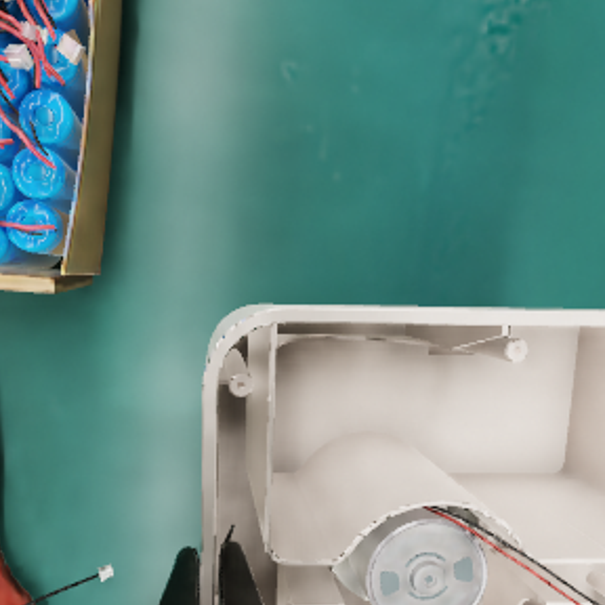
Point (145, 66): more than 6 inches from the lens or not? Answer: yes
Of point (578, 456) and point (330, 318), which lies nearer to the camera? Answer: point (330, 318)
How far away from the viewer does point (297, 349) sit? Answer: I'd estimate 4.4 inches.
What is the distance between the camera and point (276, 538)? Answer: Depth: 3.2 inches.
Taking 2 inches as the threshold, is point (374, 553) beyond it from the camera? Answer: yes
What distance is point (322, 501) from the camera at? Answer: It's roughly 3.7 inches from the lens.
